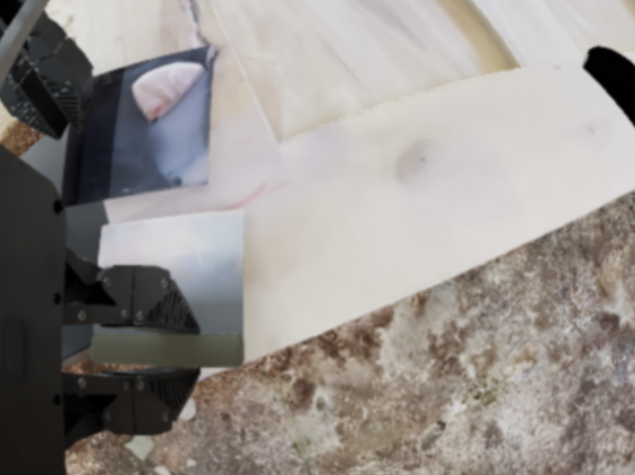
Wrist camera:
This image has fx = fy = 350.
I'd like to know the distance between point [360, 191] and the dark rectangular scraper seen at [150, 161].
The estimated distance from the dark rectangular scraper seen at [150, 161] to point [360, 191] is 6.0in.

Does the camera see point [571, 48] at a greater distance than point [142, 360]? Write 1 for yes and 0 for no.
1

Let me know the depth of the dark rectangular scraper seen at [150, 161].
In this image, the depth of the dark rectangular scraper seen at [150, 161] is roughly 9.3in.

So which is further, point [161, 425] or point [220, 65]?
Looking at point [161, 425] and point [220, 65], the one further back is point [220, 65].

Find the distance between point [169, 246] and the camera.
Seen from the camera, point [169, 246] lies at a depth of 8.4in.

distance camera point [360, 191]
The depth of point [360, 191] is 9.0in.

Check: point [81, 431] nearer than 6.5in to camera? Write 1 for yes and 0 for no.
1

